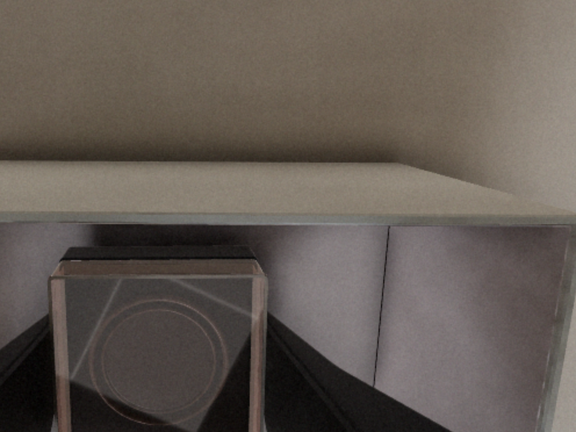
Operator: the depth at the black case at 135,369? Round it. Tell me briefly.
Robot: Roughly 8 cm from the viewpoint.
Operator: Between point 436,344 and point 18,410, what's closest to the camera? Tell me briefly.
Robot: Looks like point 18,410.
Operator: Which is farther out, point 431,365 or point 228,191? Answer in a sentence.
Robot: My answer is point 431,365.
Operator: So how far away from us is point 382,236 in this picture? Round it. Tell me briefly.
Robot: 12 cm.
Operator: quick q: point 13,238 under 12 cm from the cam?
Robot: yes
